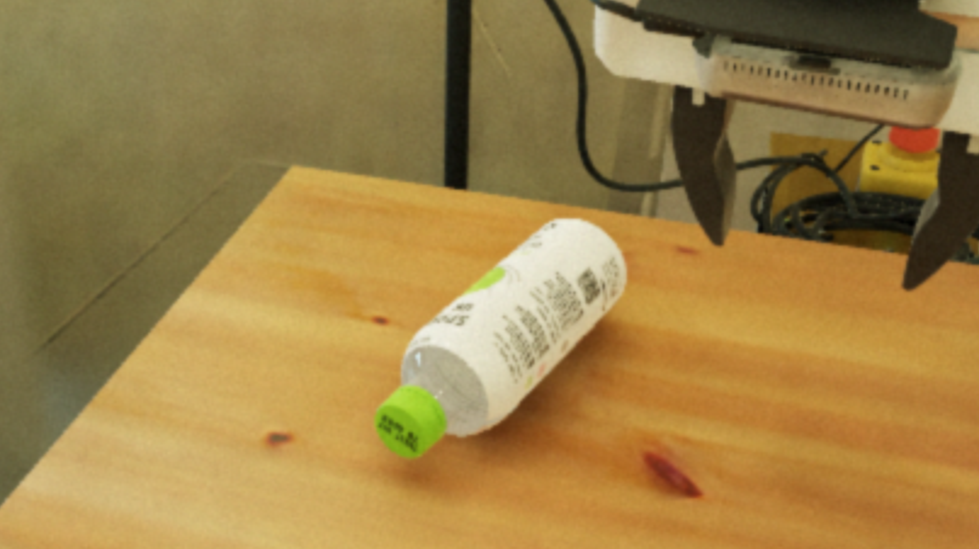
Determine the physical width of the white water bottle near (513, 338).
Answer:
roughly 6 cm
